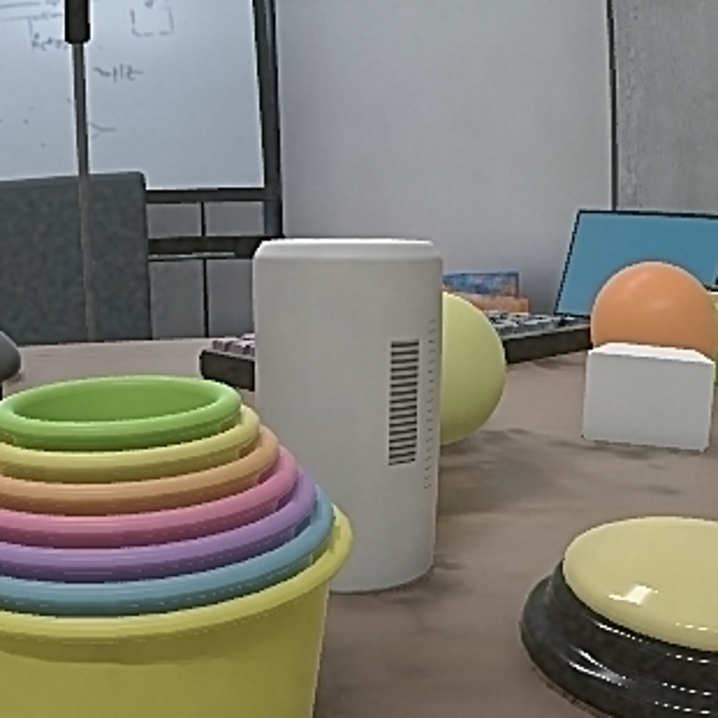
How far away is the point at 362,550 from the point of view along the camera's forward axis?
0.726 ft

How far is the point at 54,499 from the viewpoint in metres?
0.12

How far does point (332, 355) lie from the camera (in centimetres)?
21.3

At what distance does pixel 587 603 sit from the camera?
7.26 inches

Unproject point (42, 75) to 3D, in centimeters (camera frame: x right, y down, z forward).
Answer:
(-49.0, -47.9, 134.3)

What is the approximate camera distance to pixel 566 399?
0.49 meters

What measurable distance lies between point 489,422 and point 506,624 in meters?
0.22

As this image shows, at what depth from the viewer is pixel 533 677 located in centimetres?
18.6

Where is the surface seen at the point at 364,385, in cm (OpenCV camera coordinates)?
(0.1, 0.6, 21.5)

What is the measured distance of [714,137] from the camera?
152.3cm

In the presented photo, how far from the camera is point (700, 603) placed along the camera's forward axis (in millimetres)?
170

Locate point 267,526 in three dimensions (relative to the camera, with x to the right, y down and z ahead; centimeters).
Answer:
(-1.4, 2.6, 13.5)

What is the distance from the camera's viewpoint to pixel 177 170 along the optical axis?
1394mm

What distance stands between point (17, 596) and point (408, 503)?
0.12 m
